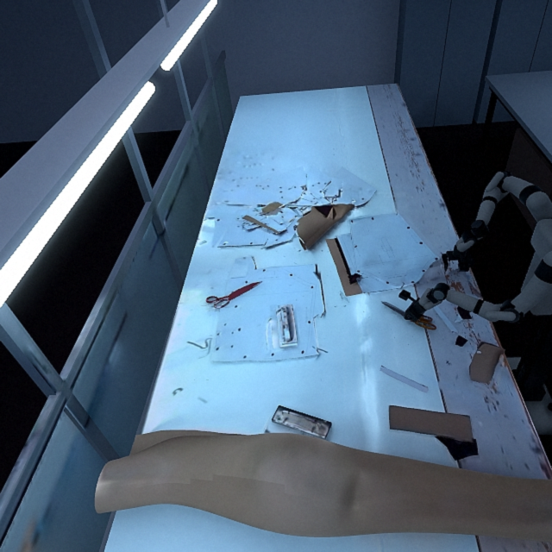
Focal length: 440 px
The distance between the lens and the large brown roll @ (202, 471) is one hundred forty-nine centimetres.
The photo places the weight @ (312, 427) at a depth of one hundred seventy-four centimetres.
Between the pale blue pattern sheet @ (363, 251) and the weight @ (312, 427), the distance is one hundred thirteen centimetres.
